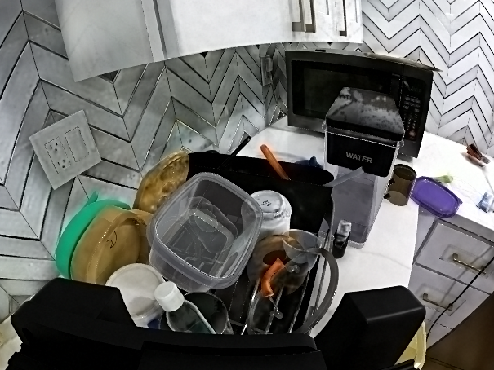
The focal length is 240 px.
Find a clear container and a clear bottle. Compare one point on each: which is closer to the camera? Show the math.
Clear container: pixel (207, 237), depth: about 33.9 cm
Clear bottle: pixel (179, 309), depth: about 21.2 cm
Compare the depths: 21.2 < 33.9
Closer: clear bottle
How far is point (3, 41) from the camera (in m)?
0.247
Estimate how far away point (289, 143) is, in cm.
84.6
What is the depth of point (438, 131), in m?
0.781
